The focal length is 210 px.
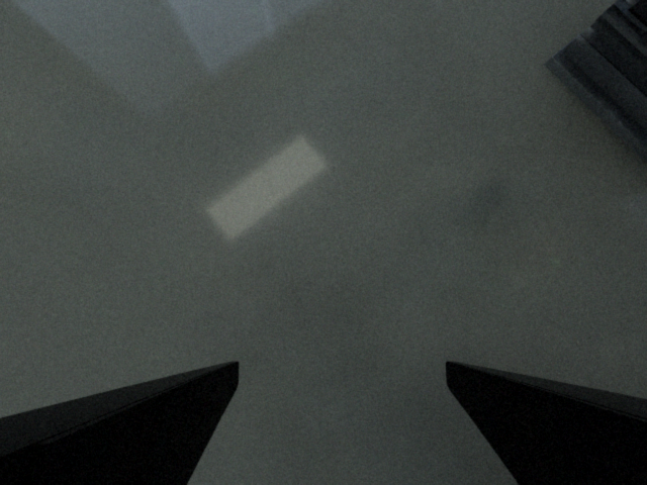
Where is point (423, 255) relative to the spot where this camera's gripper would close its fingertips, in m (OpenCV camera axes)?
(0.081, -0.043, 0.100)

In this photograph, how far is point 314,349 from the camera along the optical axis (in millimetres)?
180

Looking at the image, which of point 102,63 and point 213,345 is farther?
point 102,63

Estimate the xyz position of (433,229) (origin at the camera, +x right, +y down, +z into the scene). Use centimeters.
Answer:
(9.9, -1.1, 18.9)

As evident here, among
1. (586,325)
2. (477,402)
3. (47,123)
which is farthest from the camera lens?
(47,123)

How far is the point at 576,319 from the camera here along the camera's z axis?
18.0 centimetres

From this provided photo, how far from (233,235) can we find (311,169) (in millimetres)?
95

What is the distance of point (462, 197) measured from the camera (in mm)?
192

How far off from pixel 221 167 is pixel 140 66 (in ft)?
0.451

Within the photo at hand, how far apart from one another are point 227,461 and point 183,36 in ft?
1.298

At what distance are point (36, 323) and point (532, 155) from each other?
474 mm

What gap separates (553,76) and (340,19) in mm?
216

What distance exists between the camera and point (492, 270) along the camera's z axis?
0.185 metres

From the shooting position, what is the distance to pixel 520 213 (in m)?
0.189

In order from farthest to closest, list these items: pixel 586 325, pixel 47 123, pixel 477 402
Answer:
1. pixel 47 123
2. pixel 586 325
3. pixel 477 402

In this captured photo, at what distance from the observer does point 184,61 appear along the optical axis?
0.209 m

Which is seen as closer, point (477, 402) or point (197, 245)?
point (477, 402)

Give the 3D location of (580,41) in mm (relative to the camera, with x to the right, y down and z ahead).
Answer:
(226, -176, 184)

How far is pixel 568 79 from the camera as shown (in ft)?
0.644

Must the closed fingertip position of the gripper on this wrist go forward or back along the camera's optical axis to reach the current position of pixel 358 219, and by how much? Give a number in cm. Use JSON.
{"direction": "forward", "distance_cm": 10.4}

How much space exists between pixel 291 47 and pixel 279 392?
32.3cm

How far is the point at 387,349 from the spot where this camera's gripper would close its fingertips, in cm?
11.1

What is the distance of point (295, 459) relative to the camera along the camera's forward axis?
6.75 inches

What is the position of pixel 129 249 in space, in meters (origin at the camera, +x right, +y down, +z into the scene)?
(-0.177, 0.006, 0.190)

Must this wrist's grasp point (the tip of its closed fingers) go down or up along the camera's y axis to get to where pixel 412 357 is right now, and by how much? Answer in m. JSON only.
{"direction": "down", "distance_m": 0.044}

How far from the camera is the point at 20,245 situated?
7.56 inches
